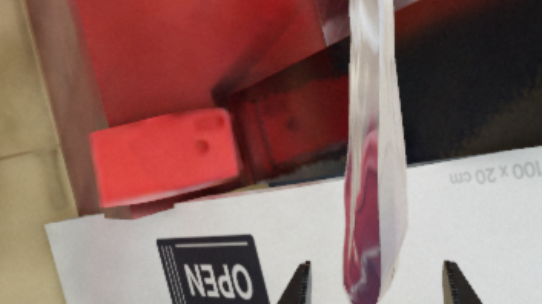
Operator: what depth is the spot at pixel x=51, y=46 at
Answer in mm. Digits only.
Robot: 1133
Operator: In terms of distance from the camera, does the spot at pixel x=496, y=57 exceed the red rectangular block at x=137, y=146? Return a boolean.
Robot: False
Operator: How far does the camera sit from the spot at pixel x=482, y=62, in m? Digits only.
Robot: 0.468
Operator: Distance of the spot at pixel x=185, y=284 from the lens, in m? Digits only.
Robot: 0.926
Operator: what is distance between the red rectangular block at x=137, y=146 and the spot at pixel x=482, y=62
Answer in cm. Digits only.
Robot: 48.6
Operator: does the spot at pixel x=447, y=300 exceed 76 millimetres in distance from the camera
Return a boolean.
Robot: True
